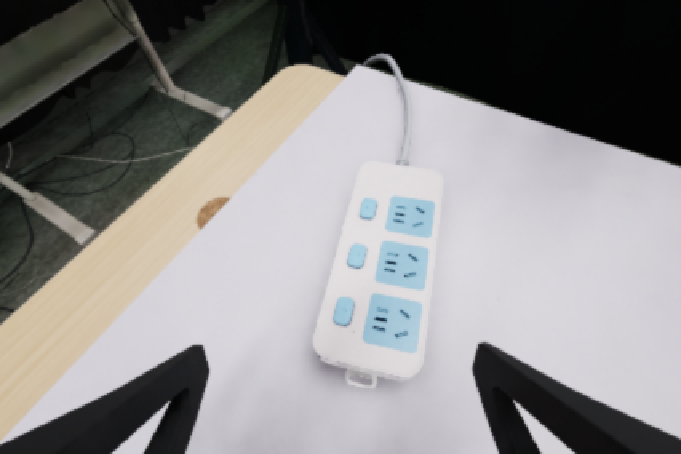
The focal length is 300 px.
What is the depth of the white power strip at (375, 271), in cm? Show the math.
Actual size: about 6.8 cm
Edge pixels: (334, 261), (431, 285)
Size in the image = sqrt((431 - 334)^2 + (285 - 261)^2) = 100 px
Distance from the camera = focal length * actual size / size in the image = 300 * 6.8 / 100 = 20.4 cm
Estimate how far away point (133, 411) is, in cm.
7.3
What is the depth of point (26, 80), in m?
0.974
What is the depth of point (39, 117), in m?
1.246
